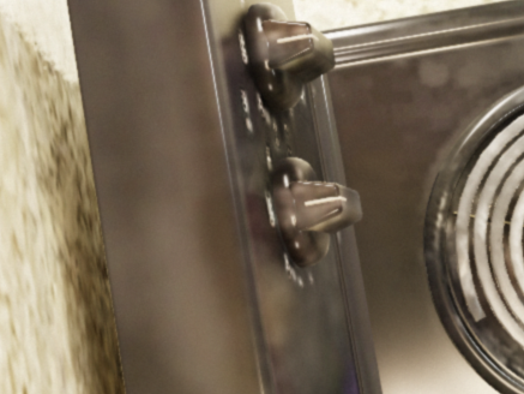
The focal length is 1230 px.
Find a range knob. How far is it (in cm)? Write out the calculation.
Position in the image: (295, 63)
Opposite edges: (254, 73), (306, 22)
Size in pixels = √((306 - 254)² + (73 - 22)²) = 73 px
Actual size ≈ 3.3 cm
Distance from the camera = focal length × actual size / size in pixels = 1230 × 3.3 / 73 = 55.6 cm
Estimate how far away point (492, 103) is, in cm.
79.7
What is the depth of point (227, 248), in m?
0.496
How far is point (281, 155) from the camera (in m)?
0.567
